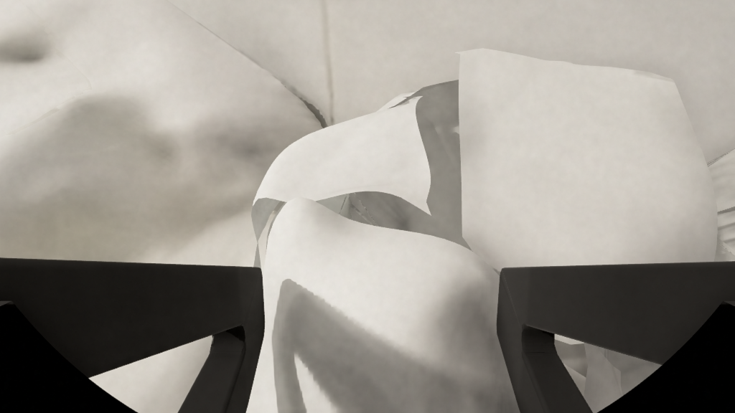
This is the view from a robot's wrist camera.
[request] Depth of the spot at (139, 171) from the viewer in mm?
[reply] 258
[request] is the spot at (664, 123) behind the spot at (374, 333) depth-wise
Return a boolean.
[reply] True
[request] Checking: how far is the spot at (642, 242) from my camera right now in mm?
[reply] 119
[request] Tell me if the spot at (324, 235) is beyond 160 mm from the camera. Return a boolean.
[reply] False
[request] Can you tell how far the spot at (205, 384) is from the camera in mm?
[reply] 74
